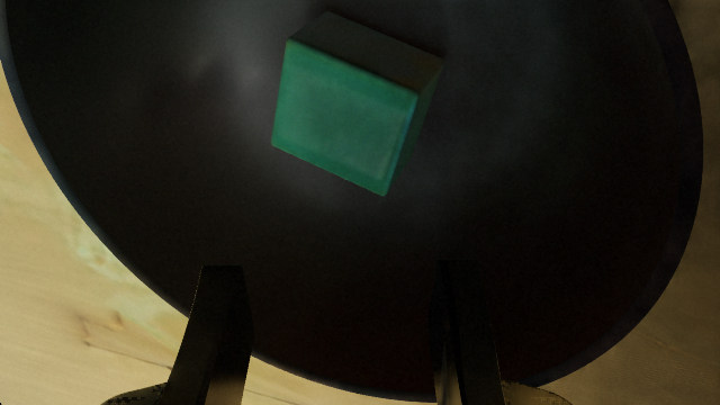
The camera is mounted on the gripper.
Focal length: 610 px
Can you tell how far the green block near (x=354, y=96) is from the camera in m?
0.167 m.
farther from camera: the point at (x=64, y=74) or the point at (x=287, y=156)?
The point at (x=287, y=156).
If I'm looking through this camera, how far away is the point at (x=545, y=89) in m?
0.171 m.
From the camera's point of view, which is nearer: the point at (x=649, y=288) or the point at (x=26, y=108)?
The point at (x=649, y=288).
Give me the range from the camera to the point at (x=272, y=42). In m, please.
0.198 m.
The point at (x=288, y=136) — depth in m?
0.185 m.
